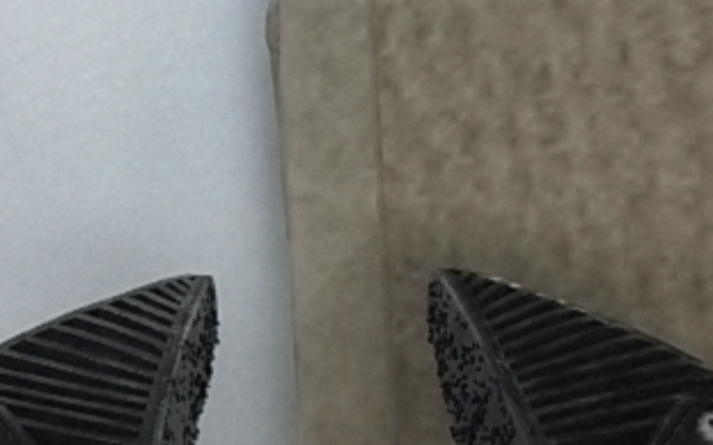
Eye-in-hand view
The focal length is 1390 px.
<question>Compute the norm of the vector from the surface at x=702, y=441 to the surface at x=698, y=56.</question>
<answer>about 8.0 centimeters</answer>
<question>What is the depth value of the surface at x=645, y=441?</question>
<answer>about 15.5 centimeters</answer>
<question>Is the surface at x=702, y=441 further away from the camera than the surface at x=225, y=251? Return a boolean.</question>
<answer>false</answer>
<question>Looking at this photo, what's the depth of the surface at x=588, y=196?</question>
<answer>about 21.2 centimeters</answer>
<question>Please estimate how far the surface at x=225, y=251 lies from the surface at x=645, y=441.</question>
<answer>about 11.0 centimeters</answer>
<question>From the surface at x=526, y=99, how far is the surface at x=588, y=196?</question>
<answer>about 1.9 centimeters</answer>
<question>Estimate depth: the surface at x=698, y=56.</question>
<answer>about 21.3 centimeters</answer>
